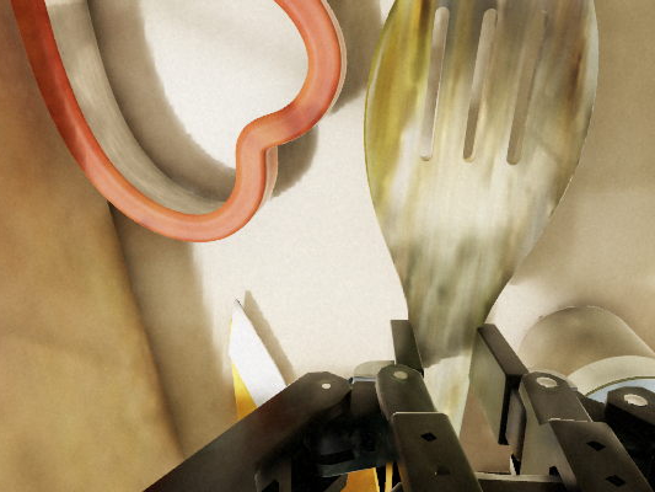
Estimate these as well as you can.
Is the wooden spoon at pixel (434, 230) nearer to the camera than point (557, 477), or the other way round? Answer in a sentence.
Between point (557, 477) and the wooden spoon at pixel (434, 230), the one more in the foreground is point (557, 477).
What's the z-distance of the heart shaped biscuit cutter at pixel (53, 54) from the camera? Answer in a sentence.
In this image, the depth of the heart shaped biscuit cutter at pixel (53, 54) is roughly 0.153 metres.
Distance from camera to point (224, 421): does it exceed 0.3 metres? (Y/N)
N.
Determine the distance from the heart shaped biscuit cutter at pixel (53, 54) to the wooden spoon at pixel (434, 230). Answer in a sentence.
distance from the heart shaped biscuit cutter at pixel (53, 54) to the wooden spoon at pixel (434, 230) is roughly 0.131 metres
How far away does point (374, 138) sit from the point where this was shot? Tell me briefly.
The camera depth at point (374, 138) is 0.133 metres.
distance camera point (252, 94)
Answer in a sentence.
Relative to the camera, point (252, 94) sits at a depth of 0.191 metres.
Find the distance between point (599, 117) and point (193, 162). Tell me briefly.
As the crow flies, point (599, 117) to point (193, 162) is 0.165 metres.
